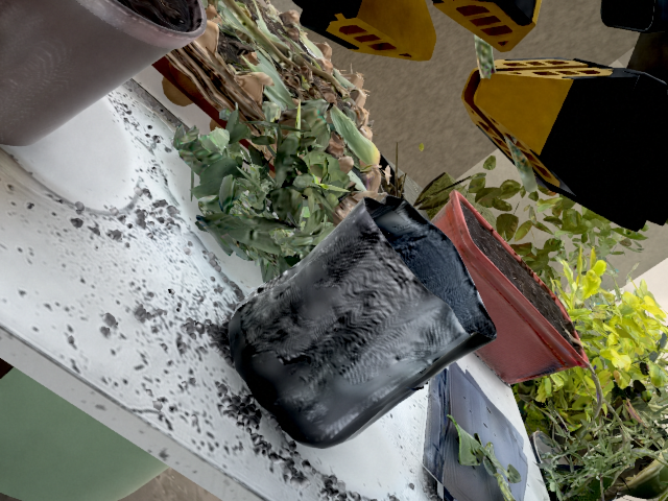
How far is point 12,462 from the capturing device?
28.13 inches

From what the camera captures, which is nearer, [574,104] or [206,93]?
[574,104]

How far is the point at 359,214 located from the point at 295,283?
0.056 meters

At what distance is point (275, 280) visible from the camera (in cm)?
48.1

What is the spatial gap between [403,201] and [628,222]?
169 mm

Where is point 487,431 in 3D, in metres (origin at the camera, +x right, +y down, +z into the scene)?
(0.136, 0.160, 0.711)

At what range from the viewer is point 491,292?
807 millimetres

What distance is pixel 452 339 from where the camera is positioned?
0.443m

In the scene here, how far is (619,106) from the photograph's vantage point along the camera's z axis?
36.3 cm

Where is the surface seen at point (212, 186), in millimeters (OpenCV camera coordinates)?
(-84, -44, 554)

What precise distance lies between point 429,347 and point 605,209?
0.122m

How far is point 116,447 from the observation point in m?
0.723

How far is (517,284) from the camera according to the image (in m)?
0.834

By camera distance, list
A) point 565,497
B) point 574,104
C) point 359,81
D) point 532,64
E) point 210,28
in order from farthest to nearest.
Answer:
point 565,497, point 359,81, point 210,28, point 532,64, point 574,104

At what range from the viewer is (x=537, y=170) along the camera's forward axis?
391mm

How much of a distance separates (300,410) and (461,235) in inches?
14.73

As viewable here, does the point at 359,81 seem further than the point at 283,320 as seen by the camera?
Yes
